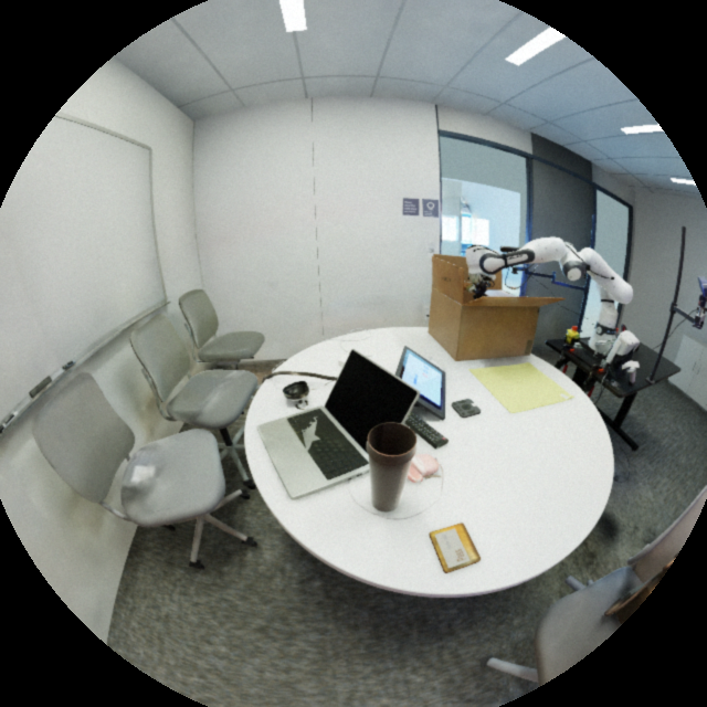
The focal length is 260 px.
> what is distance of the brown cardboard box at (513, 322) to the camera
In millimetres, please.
About 1059 millimetres.
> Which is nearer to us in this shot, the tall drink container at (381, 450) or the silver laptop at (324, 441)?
The tall drink container.
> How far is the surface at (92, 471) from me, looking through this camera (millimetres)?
About 559 millimetres.
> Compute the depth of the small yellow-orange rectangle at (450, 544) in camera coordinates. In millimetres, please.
About 406 millimetres.
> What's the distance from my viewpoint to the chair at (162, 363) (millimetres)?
About 1190 millimetres.
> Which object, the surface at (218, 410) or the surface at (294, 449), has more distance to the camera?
The surface at (218, 410).
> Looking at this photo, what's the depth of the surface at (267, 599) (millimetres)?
About 734 millimetres.
